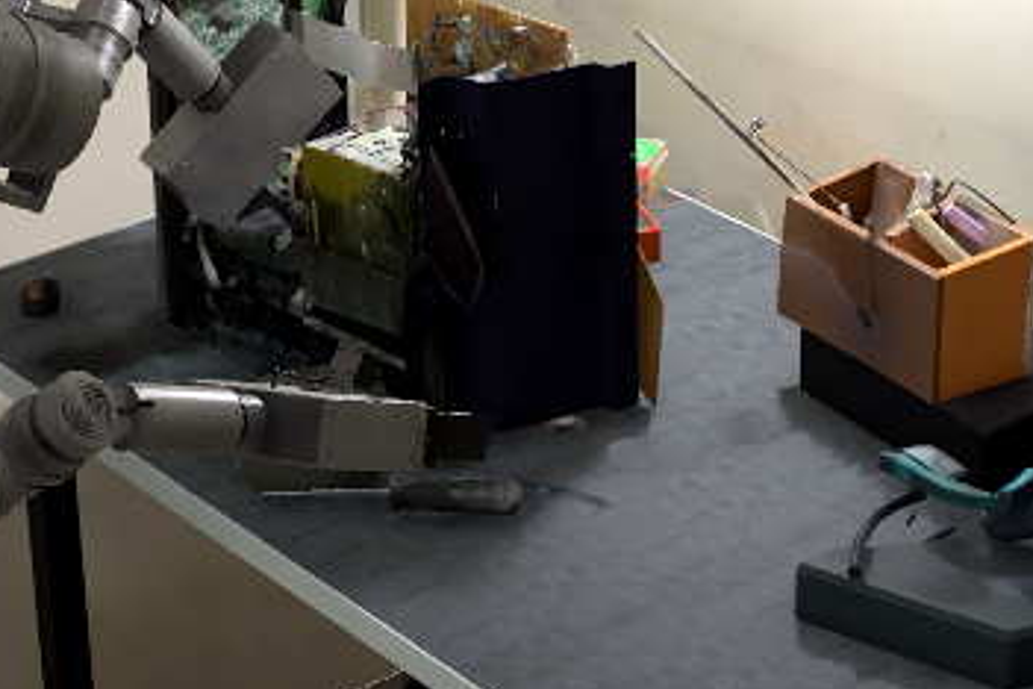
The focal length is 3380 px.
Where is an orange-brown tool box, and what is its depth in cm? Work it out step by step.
Location: (943, 340)
Edge pixels: (786, 197), (1032, 343)
Size in the image = √((1032 − 786)² + (343 − 197)²) = 286 px
Physical size ≈ 21.9 cm
Distance from the camera = focal length × physical size / size in the image = 3380 × 21.9 / 286 = 258.8 cm
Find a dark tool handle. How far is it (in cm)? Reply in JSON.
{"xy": [478, 502], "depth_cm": 251.9}
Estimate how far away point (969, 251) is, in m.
2.58
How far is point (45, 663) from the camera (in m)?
3.05
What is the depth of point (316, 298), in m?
2.70
